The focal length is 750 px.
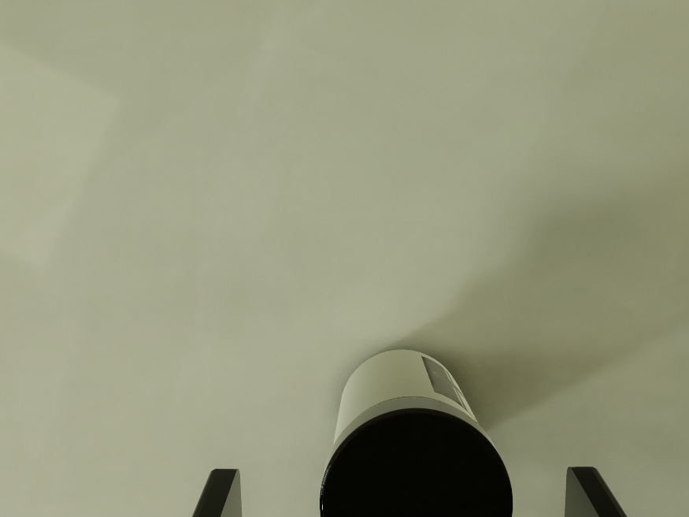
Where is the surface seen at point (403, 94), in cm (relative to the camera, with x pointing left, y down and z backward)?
(-2.0, -5.7, -26.0)

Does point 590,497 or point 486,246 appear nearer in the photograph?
point 590,497

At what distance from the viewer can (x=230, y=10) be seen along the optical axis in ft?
0.854

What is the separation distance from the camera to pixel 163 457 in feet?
0.885

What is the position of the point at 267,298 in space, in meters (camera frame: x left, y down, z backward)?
(0.027, 0.014, -0.265)

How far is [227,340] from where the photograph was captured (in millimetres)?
267

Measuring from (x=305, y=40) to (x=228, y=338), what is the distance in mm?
107

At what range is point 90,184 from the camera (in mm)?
266

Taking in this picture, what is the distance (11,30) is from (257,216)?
0.106m

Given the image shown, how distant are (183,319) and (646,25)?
7.47 inches

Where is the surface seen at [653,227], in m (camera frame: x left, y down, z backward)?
(-0.107, -0.011, -0.259)

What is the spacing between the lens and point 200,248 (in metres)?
0.265

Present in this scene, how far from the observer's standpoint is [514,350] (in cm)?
26.3

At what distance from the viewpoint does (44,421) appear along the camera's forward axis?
10.65 inches

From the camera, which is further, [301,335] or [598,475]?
[301,335]

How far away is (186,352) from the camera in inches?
10.53

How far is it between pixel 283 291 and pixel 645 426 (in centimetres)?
13.5

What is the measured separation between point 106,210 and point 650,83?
19.4cm

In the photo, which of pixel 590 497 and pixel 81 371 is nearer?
pixel 590 497

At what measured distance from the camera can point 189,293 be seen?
0.874ft

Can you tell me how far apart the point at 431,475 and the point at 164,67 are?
0.551ft
